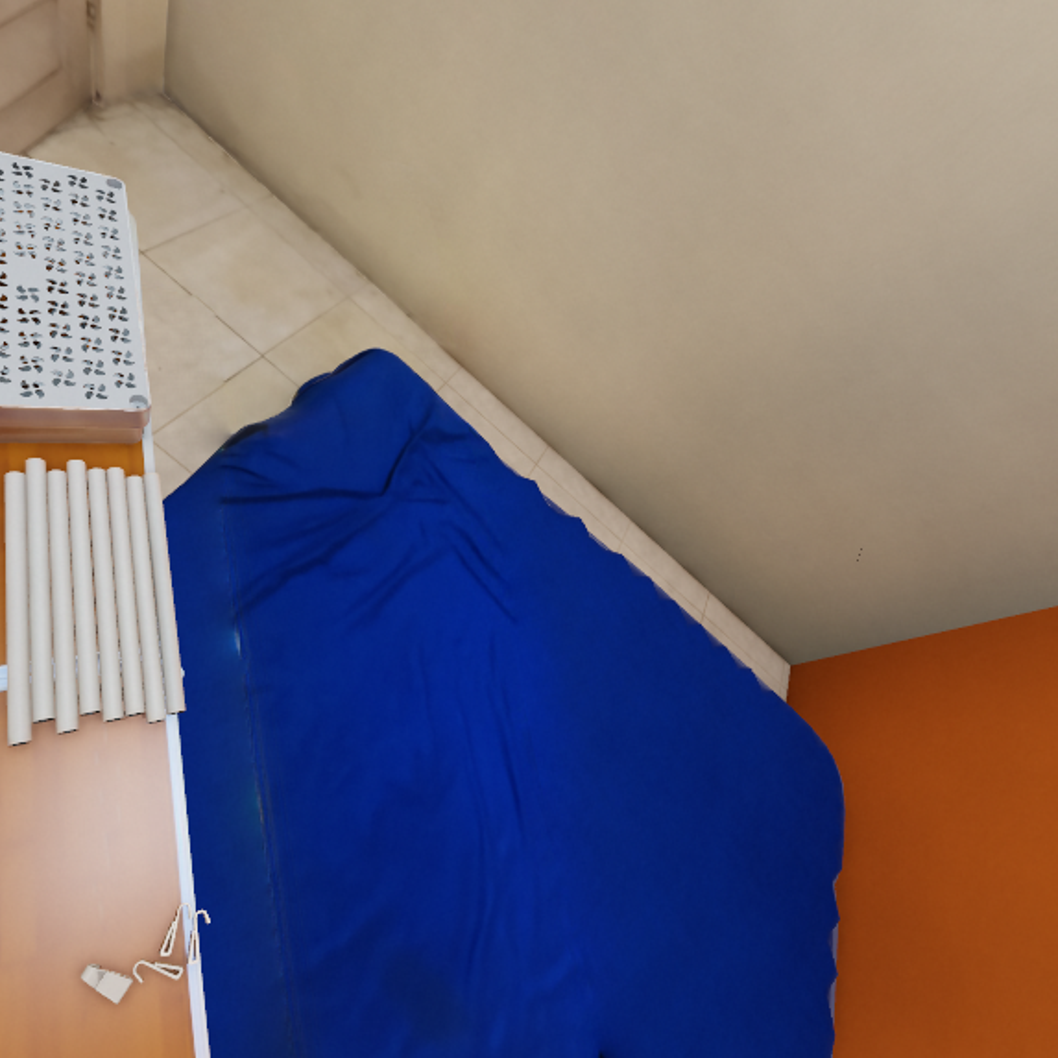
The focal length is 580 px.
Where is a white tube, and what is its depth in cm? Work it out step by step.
Location: (128, 645)
Opposite edges: (116, 467), (135, 716)
Size in pixels = √((135 - 116)² + (716 - 467)²) = 250 px
Real size ≈ 25.0 cm
Depth = focal length × real size / size in pixels = 580 × 25.0 / 250 = 58.0 cm
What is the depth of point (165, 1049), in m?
0.452
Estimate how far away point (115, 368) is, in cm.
58.8
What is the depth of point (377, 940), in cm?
91.3
